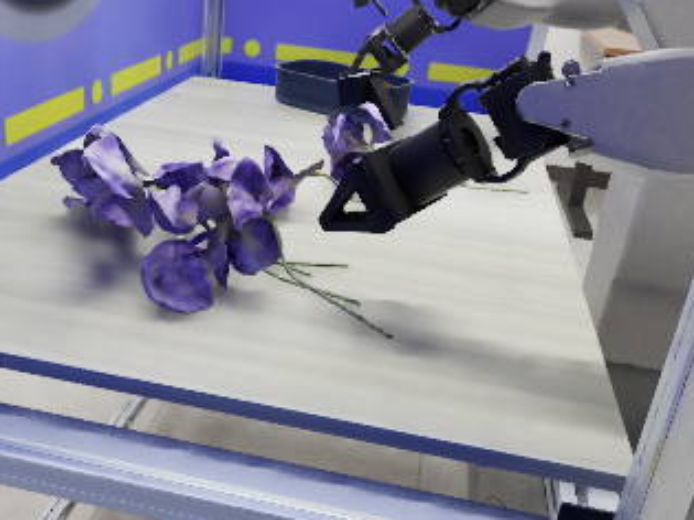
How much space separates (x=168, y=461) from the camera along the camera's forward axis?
58.5 cm

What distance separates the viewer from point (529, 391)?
0.659m

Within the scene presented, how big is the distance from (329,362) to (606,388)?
0.760ft

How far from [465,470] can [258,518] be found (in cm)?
89.3

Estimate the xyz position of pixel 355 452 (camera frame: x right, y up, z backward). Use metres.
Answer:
(0.016, -0.426, -1.749)

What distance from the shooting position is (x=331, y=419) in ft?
1.927

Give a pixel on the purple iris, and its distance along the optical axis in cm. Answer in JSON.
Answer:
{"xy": [102, 144], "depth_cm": 72.0}

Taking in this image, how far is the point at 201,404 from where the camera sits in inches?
23.56

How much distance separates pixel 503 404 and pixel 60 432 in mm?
347

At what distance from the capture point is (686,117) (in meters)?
0.593

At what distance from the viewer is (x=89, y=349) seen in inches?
24.69

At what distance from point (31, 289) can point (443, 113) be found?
1.313ft

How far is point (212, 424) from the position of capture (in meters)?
1.771

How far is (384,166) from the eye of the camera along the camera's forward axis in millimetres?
683

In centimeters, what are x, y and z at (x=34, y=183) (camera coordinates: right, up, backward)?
(-39.0, 9.4, -95.4)
